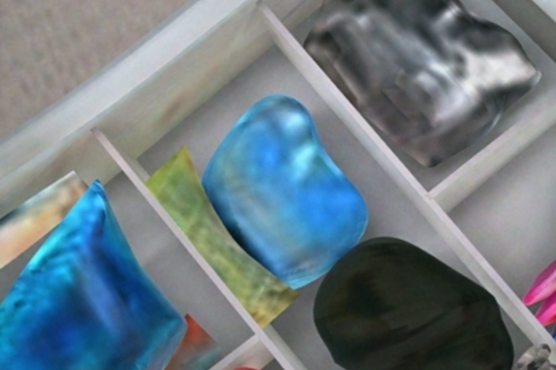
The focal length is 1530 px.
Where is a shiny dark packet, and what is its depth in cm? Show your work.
Position in the image: (451, 58)
Edge pixels: (363, 114), (460, 2)
Span in the image = √((460 - 363)² + (114 - 2)²) = 148 px
Physical span ≈ 3.5 cm
Distance = focal length × physical span / span in the image = 1530 × 3.5 / 148 = 36.2 cm
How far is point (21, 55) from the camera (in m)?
0.570
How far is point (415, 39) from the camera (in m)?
0.347
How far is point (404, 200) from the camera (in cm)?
35.3
